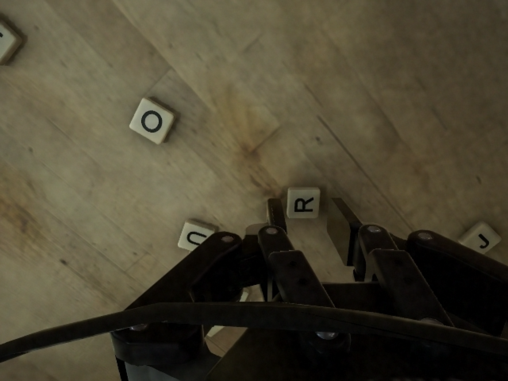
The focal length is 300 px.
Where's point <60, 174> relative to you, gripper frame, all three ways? 14.2 cm to the left, then 2.1 cm up, then 1.3 cm forward.
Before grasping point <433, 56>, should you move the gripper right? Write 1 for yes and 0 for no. 1
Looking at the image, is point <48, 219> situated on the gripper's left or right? Left.
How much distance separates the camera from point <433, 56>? Around 15.5 cm.
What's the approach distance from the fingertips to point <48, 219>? Around 1.3 cm.
